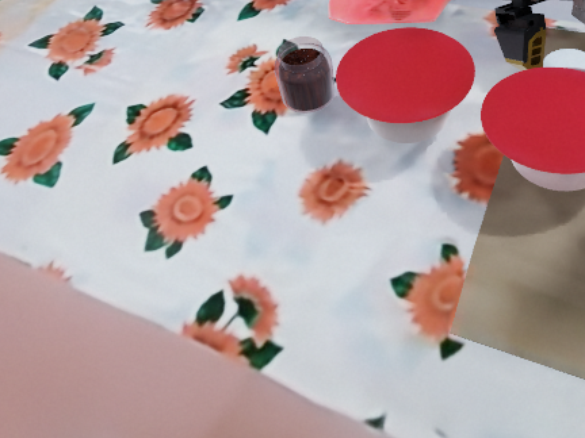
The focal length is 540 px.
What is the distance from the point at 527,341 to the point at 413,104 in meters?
0.230

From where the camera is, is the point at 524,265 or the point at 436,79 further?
the point at 436,79

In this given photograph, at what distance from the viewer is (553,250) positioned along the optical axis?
491 mm

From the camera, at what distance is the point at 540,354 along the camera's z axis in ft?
1.459

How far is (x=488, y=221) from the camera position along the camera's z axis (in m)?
0.519

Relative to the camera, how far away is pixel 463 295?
0.483m

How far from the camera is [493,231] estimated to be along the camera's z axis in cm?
51.2

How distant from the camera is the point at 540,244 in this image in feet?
1.630

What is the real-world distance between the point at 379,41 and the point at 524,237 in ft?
0.813

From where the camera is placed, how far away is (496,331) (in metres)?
0.461

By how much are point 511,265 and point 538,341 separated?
0.232 feet

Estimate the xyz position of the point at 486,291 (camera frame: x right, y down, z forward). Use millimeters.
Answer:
(170, 63, 481)

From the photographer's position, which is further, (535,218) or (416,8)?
(416,8)

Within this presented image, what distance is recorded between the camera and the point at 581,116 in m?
0.469

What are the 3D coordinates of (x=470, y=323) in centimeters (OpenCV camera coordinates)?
(15.1, 8.8, 46.8)

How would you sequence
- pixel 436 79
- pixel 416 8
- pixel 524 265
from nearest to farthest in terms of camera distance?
1. pixel 524 265
2. pixel 436 79
3. pixel 416 8

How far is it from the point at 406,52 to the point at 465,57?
0.191 feet
